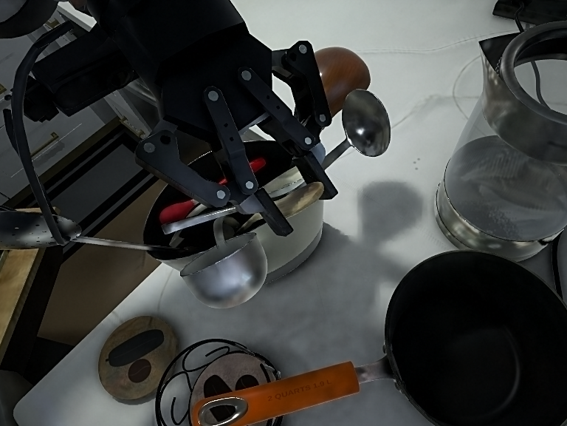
From the camera's viewpoint, the closer of the steel skimmer at (9, 221) and the point at (531, 353) is the steel skimmer at (9, 221).
Comparing how far the wooden spoon at (290, 208) and the point at (148, 151) are from the camera, the nearer is the point at (148, 151).
Measured from the camera, the metal ladle at (235, 277) is 27 centimeters away.
The distance from the pot at (481, 353) to the metal spoon at (374, 120) is 29 centimeters.
